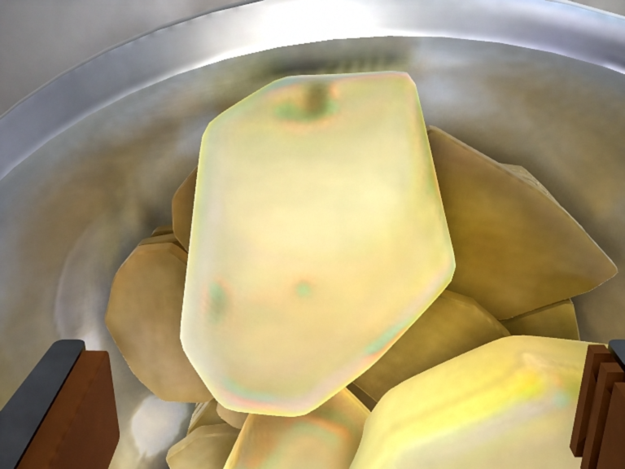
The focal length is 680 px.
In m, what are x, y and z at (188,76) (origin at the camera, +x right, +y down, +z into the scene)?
(-0.018, -0.023, 0.102)

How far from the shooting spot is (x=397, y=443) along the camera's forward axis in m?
0.132

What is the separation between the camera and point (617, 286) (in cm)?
15.8

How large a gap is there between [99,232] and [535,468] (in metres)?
0.099

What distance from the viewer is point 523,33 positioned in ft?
0.260

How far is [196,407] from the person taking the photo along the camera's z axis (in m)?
0.180

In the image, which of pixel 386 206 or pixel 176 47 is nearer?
pixel 176 47

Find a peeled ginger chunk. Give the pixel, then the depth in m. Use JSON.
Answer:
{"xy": [270, 242], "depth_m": 0.118}

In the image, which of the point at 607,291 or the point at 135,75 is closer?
the point at 135,75

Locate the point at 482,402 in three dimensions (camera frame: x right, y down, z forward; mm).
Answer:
(32, 31, 128)

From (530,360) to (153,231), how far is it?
0.286 feet

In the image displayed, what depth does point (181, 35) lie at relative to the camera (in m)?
0.081

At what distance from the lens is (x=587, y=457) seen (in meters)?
0.086

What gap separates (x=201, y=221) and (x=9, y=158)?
39mm

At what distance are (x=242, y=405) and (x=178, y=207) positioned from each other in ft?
0.138

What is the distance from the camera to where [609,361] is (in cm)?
8.4

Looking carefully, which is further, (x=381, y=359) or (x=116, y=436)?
(x=381, y=359)

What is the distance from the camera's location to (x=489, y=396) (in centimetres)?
12.8
